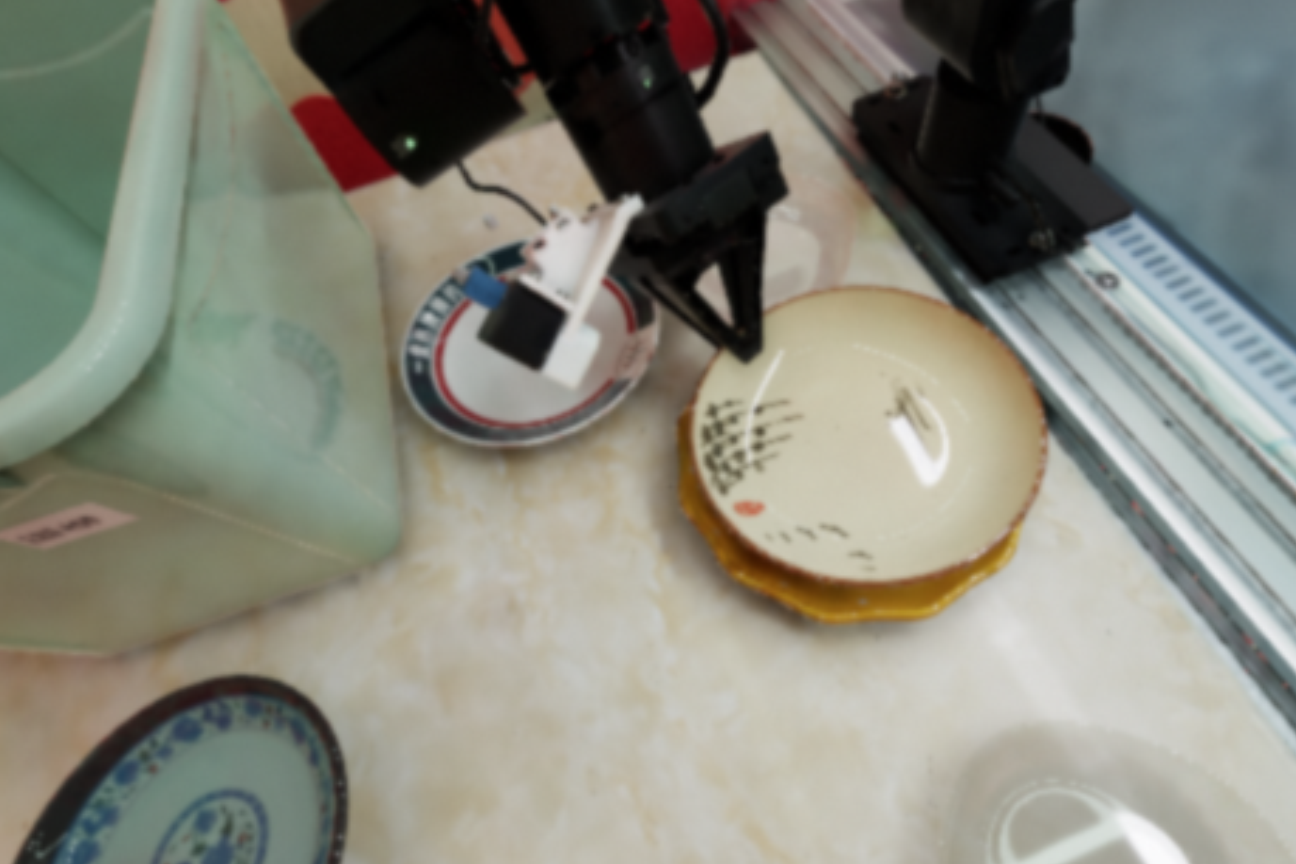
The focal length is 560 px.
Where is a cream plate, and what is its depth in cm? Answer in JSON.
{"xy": [820, 450], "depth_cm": 30.9}
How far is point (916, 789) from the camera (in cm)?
26.5
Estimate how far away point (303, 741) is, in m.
0.254
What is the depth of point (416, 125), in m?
0.221
